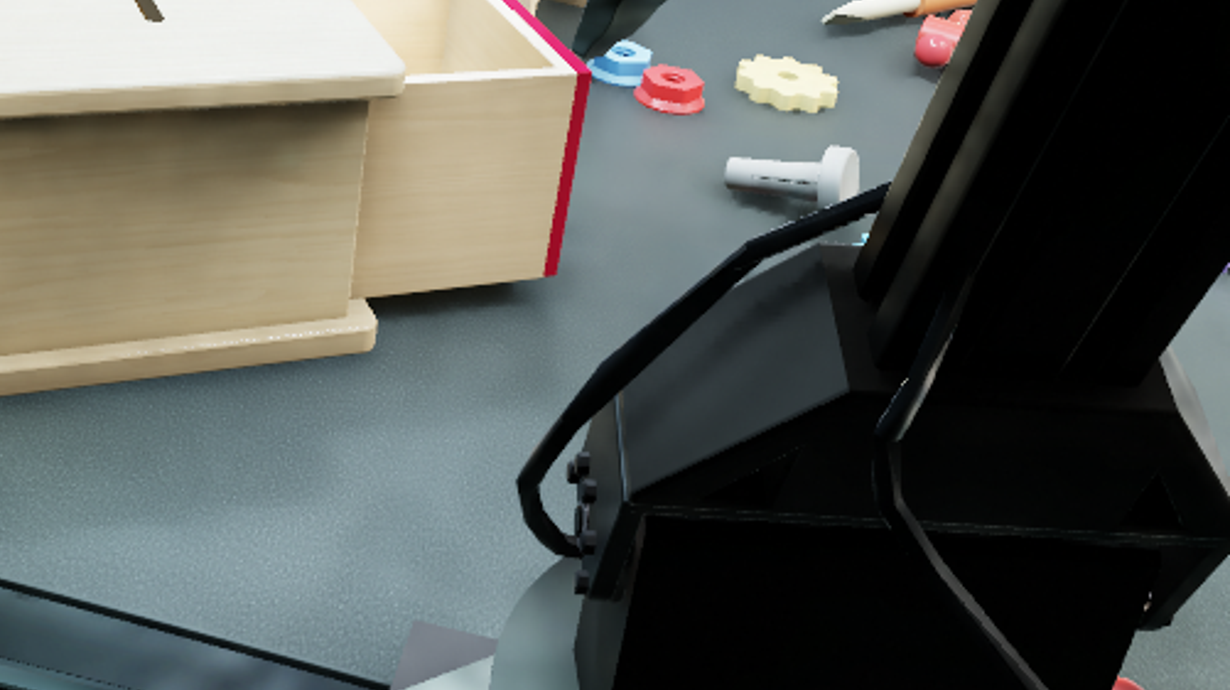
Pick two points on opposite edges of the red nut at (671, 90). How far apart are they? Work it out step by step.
Real size ≈ 3.1 cm
Edges: (641, 84), (701, 96)
Apparent size = √((701 - 641)² + (96 - 84)²) = 61 px
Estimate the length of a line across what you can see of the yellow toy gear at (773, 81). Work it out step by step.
Real size ≈ 5.2 cm
Edges: (736, 79), (836, 87)
Apparent size = √((836 - 736)² + (87 - 79)²) = 100 px
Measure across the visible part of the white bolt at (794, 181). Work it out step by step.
Real size ≈ 5.8 cm
Edges: (727, 189), (859, 175)
Apparent size = √((859 - 727)² + (189 - 175)²) = 133 px
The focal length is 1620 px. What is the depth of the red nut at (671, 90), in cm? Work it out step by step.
Distance = focal length × real size / apparent size = 1620 × 3.1 / 61 = 82.3 cm
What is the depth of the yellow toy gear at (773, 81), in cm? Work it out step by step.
Distance = focal length × real size / apparent size = 1620 × 5.2 / 100 = 84.2 cm
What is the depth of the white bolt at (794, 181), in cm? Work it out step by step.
Distance = focal length × real size / apparent size = 1620 × 5.8 / 133 = 70.6 cm
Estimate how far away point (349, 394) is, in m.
0.565
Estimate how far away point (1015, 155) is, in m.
0.200
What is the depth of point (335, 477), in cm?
52.3
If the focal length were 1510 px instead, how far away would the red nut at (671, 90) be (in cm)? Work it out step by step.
Distance = focal length × real size / apparent size = 1510 × 3.1 / 61 = 76.7 cm
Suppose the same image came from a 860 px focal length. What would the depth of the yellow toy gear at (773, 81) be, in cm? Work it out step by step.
Distance = focal length × real size / apparent size = 860 × 5.2 / 100 = 44.7 cm
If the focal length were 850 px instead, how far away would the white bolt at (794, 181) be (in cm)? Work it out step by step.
Distance = focal length × real size / apparent size = 850 × 5.8 / 133 = 37.1 cm
